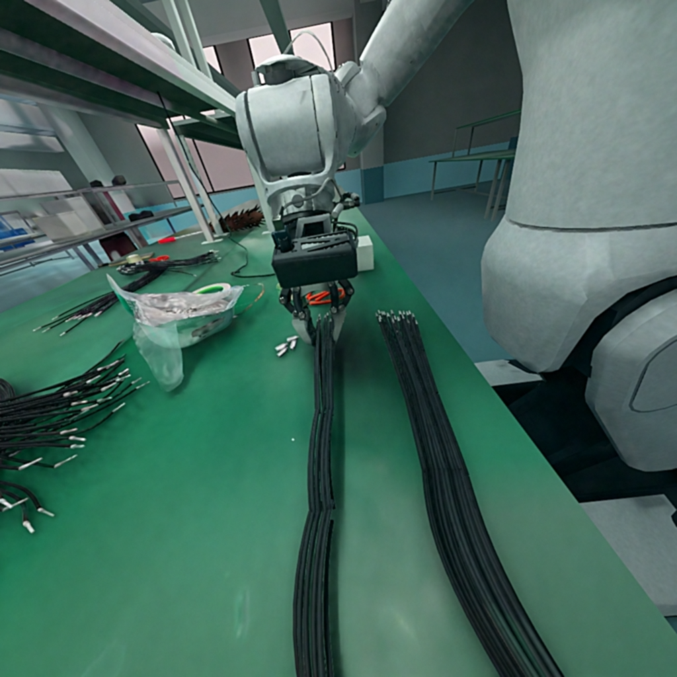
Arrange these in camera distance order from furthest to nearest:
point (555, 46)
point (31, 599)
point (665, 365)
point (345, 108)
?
point (345, 108), point (665, 365), point (555, 46), point (31, 599)

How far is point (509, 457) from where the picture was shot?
0.648ft

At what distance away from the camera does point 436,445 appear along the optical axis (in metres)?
0.188

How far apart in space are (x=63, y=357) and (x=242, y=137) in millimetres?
541

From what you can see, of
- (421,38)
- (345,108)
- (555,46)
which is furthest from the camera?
(421,38)

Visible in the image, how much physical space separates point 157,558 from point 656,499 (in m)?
0.853

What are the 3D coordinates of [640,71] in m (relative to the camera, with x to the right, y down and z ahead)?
(0.208, -0.184, 0.154)

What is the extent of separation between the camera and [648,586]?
38.9 centimetres

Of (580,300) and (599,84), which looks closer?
(599,84)

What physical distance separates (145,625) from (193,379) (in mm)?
244

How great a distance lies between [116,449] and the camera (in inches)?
10.13

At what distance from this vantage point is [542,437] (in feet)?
1.897

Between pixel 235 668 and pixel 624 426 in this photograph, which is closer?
pixel 235 668

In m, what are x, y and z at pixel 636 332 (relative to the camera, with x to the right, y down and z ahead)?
(0.299, -0.006, 0.224)

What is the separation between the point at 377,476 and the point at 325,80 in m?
0.375

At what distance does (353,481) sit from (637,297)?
328 millimetres

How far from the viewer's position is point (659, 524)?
0.431 metres

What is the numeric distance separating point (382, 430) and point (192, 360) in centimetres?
32.5

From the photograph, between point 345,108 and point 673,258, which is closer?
point 673,258

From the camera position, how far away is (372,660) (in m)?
0.127

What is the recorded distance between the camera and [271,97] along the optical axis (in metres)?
0.217

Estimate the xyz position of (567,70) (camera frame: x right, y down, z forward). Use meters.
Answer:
(0.191, -0.223, 0.186)

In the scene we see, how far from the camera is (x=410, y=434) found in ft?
0.738
